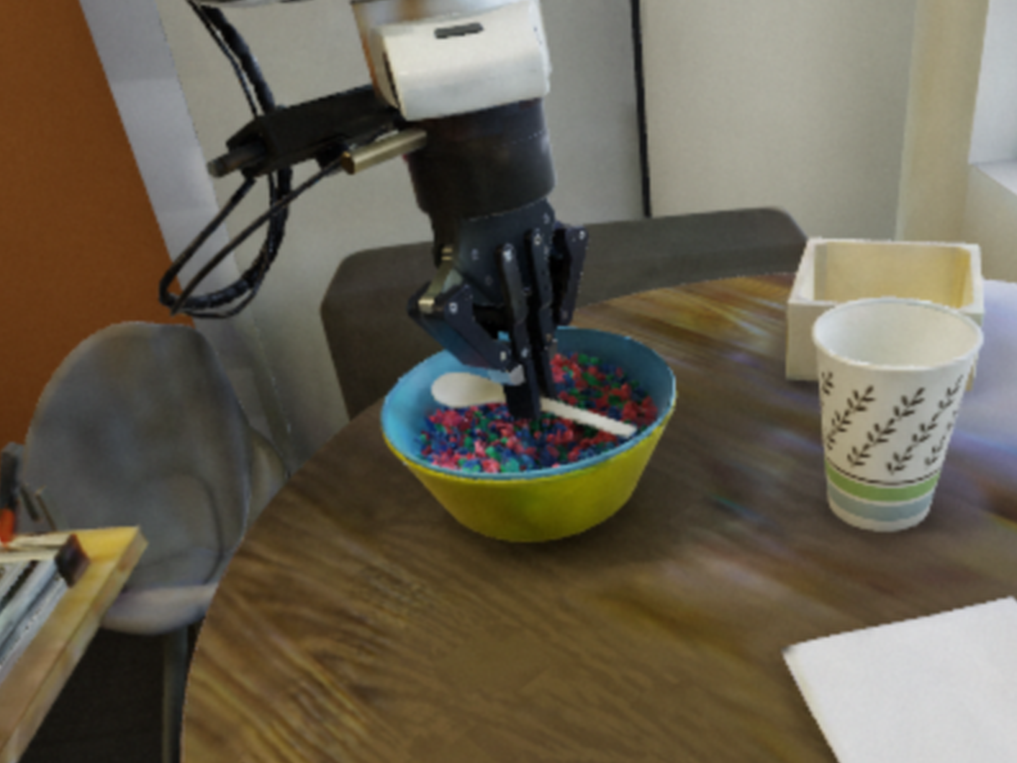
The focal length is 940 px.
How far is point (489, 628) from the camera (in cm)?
49.5
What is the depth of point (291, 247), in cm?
206.7
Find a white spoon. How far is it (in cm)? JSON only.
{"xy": [473, 394], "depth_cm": 59.2}
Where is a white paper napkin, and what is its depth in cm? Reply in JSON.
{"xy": [895, 705], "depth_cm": 43.0}
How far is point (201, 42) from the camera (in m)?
1.830
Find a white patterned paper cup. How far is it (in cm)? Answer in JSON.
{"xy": [892, 342], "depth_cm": 54.7}
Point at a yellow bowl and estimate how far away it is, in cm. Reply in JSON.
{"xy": [548, 497], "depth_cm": 50.3}
